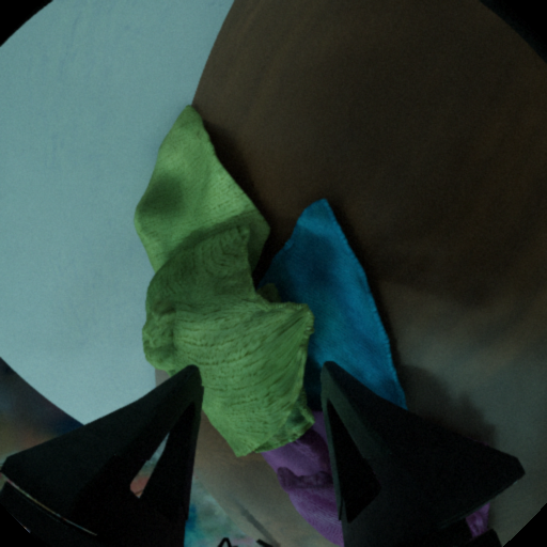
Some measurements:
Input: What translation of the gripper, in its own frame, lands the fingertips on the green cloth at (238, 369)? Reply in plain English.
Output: You'd move 15 millimetres left, 29 millimetres down and 35 millimetres forward.
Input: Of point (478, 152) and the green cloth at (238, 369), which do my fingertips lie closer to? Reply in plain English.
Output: The green cloth at (238, 369) is the closer one.
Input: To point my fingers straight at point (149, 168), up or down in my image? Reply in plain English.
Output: Up from the camera's view.
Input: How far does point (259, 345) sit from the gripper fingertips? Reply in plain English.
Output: roughly 31 millimetres
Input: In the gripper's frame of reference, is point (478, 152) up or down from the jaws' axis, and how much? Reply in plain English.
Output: The gripper's vertical error to point (478, 152), expressed in its own frame, is 95 millimetres up.
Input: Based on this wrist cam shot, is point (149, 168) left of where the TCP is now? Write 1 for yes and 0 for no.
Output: 1
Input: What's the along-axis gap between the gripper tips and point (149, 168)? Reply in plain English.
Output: Roughly 221 millimetres.
